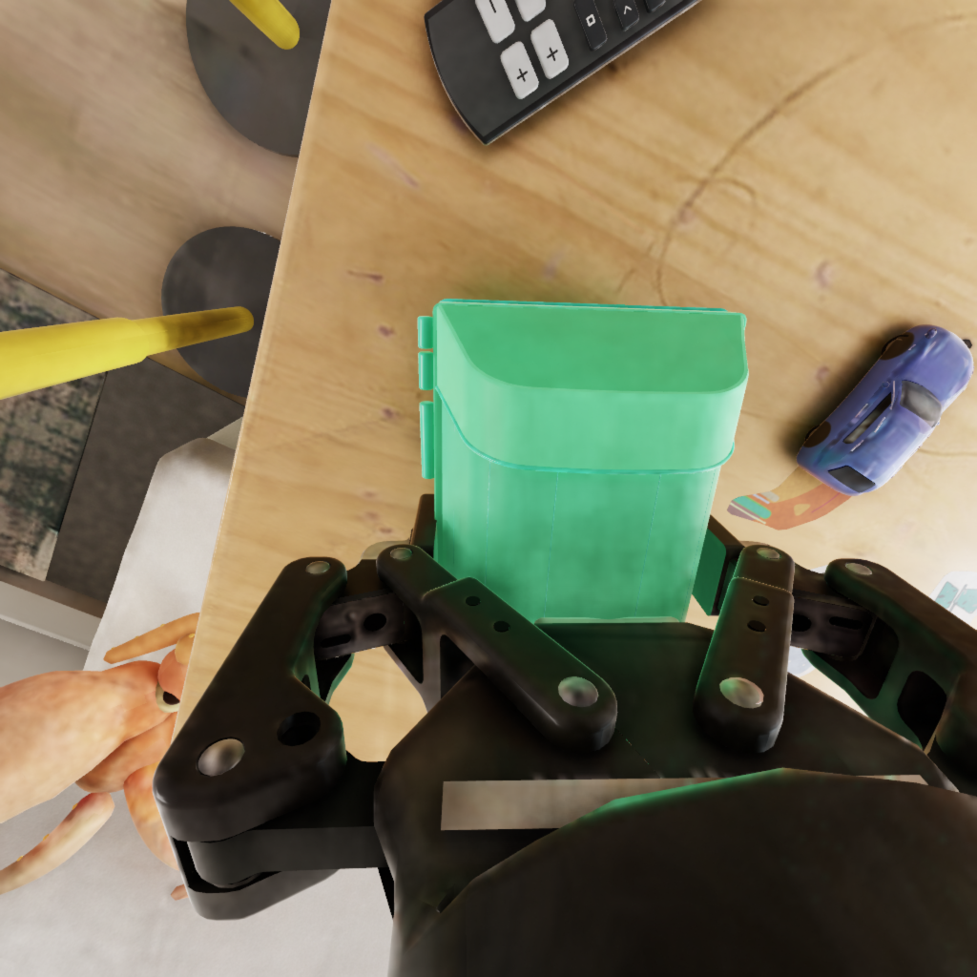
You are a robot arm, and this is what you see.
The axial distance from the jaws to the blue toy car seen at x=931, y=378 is 2.5 cm.
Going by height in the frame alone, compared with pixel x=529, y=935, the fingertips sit higher.
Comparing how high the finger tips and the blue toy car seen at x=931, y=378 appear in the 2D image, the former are lower.
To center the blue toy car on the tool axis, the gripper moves 14.6 cm to the right and 4.0 cm up.
